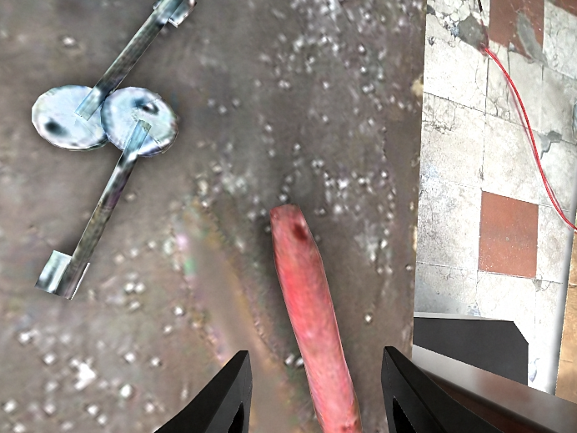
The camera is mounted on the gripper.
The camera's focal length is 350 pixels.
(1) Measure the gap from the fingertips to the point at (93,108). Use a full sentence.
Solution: The straight-line distance between the gripper tips and the point at (93,108) is 12.3 centimeters.
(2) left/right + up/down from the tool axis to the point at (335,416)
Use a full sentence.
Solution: In the wrist camera view, aligning the jaws with the point at (335,416) takes a move of 0.8 centimeters right and 4.4 centimeters down.
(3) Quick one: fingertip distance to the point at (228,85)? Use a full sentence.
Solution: The gap between the jaw tips and the point at (228,85) is about 12.4 centimeters.
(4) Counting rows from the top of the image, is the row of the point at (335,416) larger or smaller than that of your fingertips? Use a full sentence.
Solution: The row number is larger for the point at (335,416).
